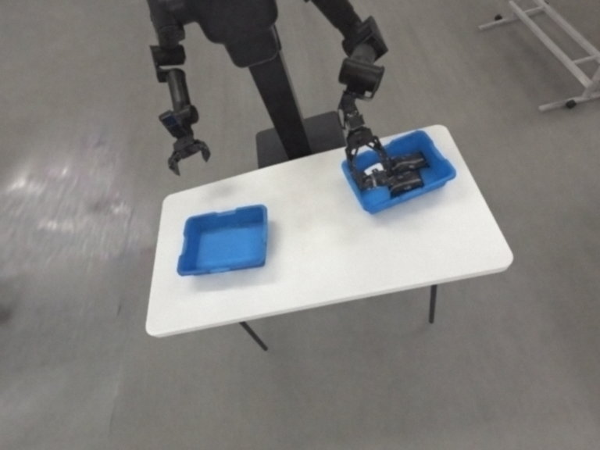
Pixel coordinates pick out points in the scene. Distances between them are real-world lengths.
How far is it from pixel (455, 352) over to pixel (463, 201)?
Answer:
0.8 m
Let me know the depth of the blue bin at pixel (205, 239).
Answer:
1.2 m
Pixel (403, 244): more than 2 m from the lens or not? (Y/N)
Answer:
N
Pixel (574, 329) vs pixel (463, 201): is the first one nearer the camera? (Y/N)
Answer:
N
